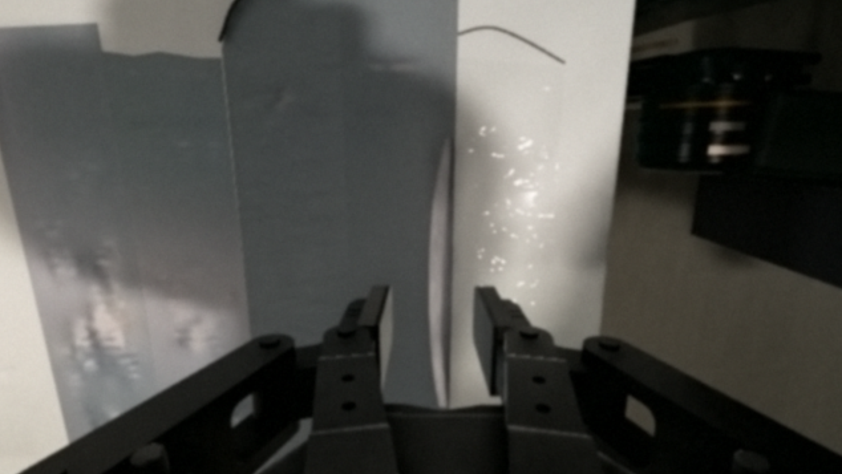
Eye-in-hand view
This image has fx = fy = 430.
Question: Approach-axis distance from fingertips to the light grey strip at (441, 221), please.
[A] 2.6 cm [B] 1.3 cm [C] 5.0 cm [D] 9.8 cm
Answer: [C]

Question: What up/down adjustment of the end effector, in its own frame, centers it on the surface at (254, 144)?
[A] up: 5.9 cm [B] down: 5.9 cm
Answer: [A]

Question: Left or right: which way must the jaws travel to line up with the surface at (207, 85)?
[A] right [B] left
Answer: [B]

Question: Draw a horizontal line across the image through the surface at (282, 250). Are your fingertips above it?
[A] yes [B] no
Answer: [B]

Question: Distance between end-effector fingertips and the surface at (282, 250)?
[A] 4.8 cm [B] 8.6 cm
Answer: [B]

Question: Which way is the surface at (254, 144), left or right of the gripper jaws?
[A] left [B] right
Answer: [A]

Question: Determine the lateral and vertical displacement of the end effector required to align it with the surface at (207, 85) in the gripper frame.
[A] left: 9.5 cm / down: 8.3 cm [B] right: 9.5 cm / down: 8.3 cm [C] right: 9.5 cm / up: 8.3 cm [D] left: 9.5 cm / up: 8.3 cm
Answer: [D]

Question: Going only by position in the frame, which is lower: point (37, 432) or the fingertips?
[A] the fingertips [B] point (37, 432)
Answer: [B]

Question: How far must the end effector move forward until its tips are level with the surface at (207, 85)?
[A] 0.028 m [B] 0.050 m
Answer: [B]

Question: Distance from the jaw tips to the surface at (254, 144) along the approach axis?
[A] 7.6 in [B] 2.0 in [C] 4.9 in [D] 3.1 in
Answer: [B]

